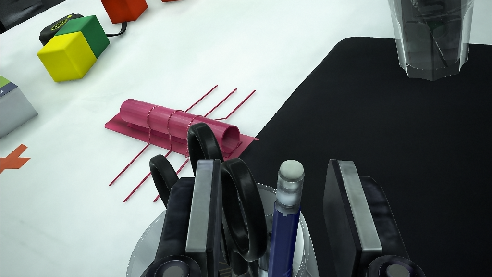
Input: how much further does the gripper need to advance to be level with pixel (134, 128)
Output: approx. 0.308 m
Input: What's the distance from the claw tips to pixel (111, 234)?
Output: approx. 0.285 m
Input: Pixel (134, 128) is on the left or the right of the end effector?
Output: left
Input: fingertips to pixel (325, 153) under 0.19 m? Write 1 for yes and 0 for no.
Output: 0
